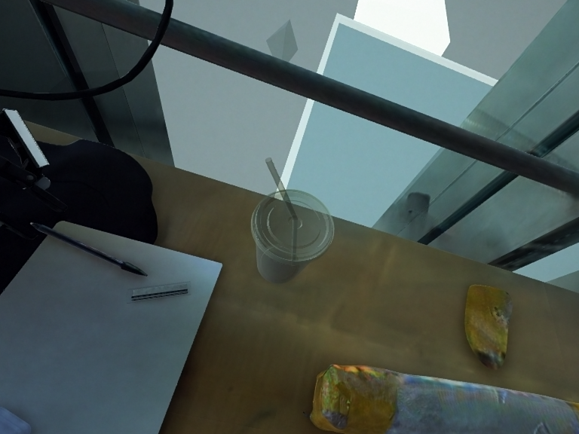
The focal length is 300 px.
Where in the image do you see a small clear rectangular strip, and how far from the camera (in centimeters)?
[148, 294], 37.8 centimeters

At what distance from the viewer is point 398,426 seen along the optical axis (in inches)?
12.19

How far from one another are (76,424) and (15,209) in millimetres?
252

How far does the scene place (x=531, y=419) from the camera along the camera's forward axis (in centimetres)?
33.0

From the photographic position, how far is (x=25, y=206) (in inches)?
15.83

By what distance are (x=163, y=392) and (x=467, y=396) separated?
347 millimetres

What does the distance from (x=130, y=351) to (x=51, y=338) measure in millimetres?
76

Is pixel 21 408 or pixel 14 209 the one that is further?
pixel 14 209

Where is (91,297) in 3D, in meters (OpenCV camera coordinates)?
(-0.217, 0.090, 0.370)

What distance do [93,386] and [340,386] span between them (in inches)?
9.89

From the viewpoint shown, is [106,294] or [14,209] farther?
[14,209]

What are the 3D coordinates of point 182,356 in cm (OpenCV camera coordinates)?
(-11.5, 15.7, 35.6)

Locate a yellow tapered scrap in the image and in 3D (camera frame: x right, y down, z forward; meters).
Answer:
[489,345], at (0.305, 0.194, 0.414)

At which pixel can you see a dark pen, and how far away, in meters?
(53,233), 0.390 meters

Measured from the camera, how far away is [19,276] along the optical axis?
1.206 ft

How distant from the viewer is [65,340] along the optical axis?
345 mm

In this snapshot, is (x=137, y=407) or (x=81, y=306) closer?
(x=137, y=407)

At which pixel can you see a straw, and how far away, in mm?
(288, 203), 322 mm

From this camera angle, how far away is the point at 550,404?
0.348 metres

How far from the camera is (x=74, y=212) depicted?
16.37 inches

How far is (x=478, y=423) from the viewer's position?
31.8 cm
